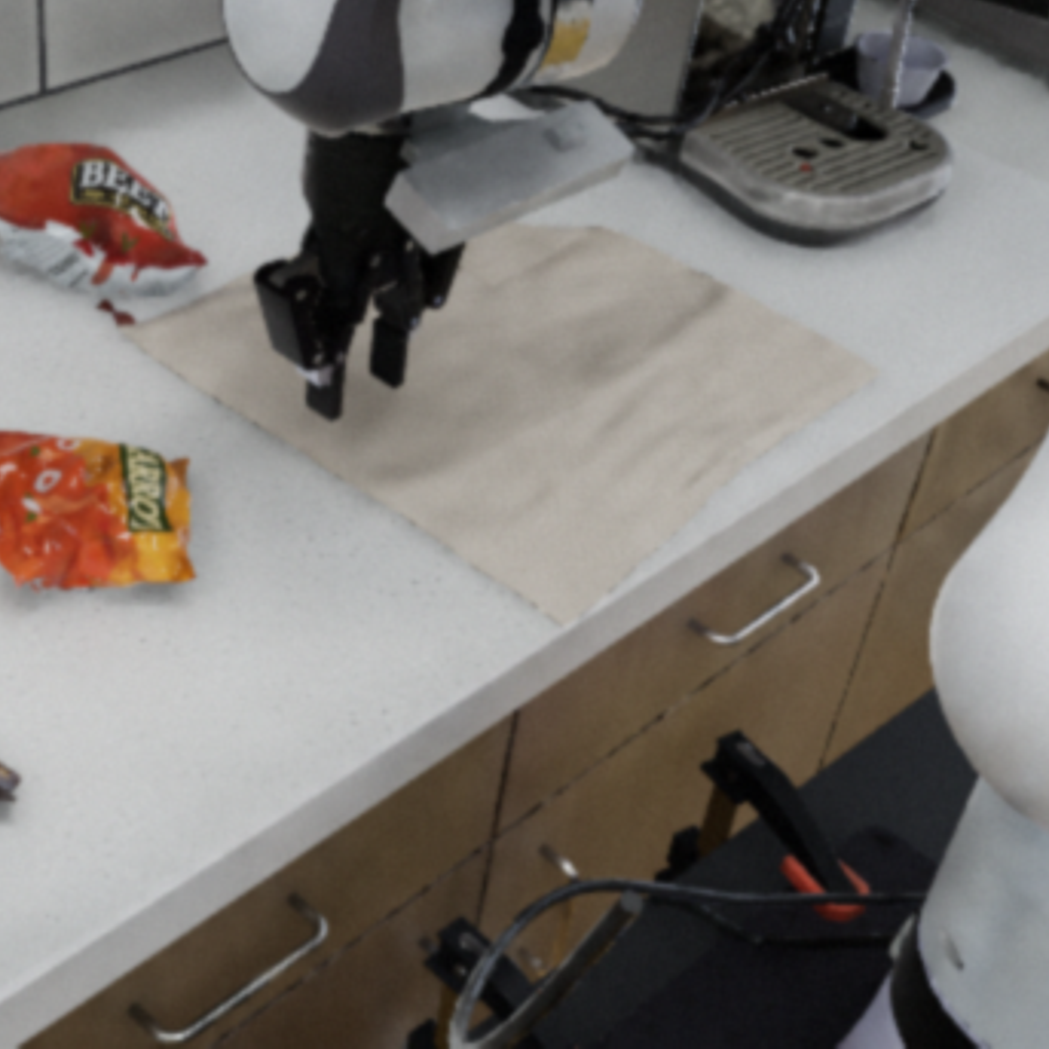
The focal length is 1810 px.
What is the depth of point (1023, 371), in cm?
134.3
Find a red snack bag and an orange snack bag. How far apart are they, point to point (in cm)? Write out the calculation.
Red snack bag: at (102, 212), depth ≈ 108.6 cm
Orange snack bag: at (59, 542), depth ≈ 88.0 cm
Offset across the image ≈ 19.4 cm
Depth offset = 108.6 − 88.0 = 20.6 cm
Total distance = √(offset across the image² + depth offset²) = √(19.4² + 20.6²) = 28.3 cm
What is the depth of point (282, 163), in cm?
128.1
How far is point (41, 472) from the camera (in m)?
0.909
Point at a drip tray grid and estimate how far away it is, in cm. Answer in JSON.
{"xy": [766, 126], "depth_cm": 130.5}
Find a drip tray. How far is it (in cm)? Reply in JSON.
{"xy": [802, 221], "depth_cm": 123.5}
